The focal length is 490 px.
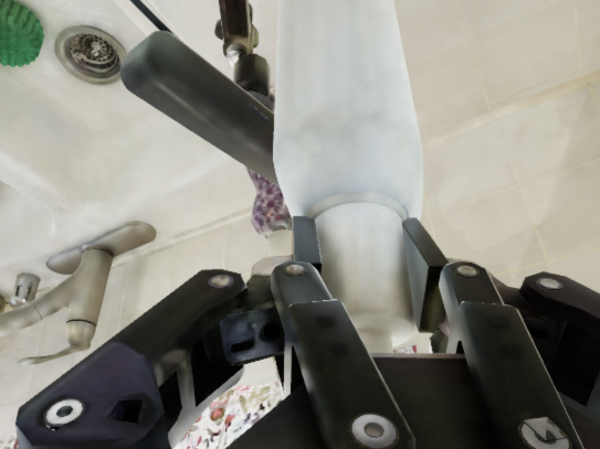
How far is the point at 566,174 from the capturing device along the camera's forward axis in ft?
1.915

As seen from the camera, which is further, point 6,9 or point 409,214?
point 6,9

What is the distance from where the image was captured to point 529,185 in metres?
0.600

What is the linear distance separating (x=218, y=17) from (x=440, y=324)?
496 millimetres

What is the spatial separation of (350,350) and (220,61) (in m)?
0.558

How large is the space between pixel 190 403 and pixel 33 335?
1023mm

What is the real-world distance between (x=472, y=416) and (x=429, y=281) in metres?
0.056

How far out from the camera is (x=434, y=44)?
0.583m

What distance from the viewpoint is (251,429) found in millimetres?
78

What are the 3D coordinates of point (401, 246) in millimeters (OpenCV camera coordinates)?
(31, 7, 152)

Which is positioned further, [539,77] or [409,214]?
[539,77]

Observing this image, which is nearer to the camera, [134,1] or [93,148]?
[134,1]

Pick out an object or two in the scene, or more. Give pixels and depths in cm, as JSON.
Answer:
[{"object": "faucet", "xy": [86, 308], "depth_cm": 81.2}, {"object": "white soap bottle", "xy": [322, 137], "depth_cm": 14.7}, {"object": "green round scouring sponge", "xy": [9, 20], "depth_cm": 70.2}]

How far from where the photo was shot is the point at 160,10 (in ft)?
1.752

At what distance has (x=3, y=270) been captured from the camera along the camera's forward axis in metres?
0.960

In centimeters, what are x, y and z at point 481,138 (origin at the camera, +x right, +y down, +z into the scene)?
(24.5, -11.6, 66.9)

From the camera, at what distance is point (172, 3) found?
52.8 centimetres

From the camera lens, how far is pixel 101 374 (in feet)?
0.272
